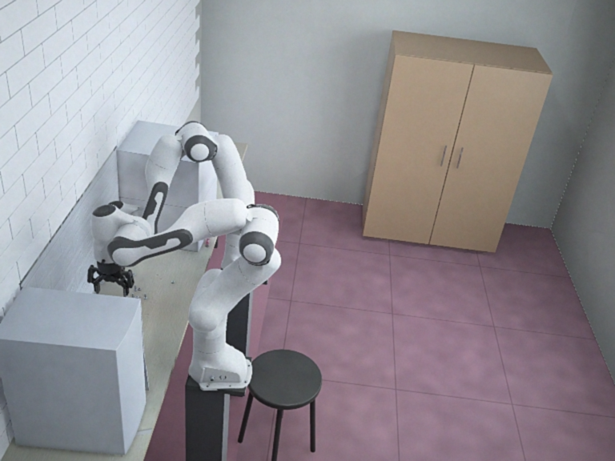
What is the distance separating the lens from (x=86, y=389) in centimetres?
188.4

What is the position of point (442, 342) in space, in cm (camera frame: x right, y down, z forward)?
(75.9, 62.8, 370.6)

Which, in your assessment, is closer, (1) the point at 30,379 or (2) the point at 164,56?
(1) the point at 30,379

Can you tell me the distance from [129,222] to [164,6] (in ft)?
5.244

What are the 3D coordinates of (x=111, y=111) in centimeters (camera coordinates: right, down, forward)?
(-77.3, -47.0, 260.2)

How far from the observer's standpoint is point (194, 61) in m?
4.050

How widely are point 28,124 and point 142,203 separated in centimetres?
97.4

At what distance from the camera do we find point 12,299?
6.319ft

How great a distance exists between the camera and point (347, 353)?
355.8 centimetres

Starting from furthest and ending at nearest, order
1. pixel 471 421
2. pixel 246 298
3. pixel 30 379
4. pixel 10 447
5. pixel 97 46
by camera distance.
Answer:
1. pixel 471 421
2. pixel 246 298
3. pixel 97 46
4. pixel 10 447
5. pixel 30 379

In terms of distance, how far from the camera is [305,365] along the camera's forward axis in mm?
2823

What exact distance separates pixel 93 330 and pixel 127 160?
106.4 centimetres

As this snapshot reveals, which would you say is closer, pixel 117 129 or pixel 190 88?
pixel 117 129

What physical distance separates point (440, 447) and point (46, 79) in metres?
2.331

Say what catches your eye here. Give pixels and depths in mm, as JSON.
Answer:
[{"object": "light grey box", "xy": [75, 375], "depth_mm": 1854}]

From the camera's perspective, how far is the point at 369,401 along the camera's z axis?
10.810 feet

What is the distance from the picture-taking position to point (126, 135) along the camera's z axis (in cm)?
282.4

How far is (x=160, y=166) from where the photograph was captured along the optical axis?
96.58 inches
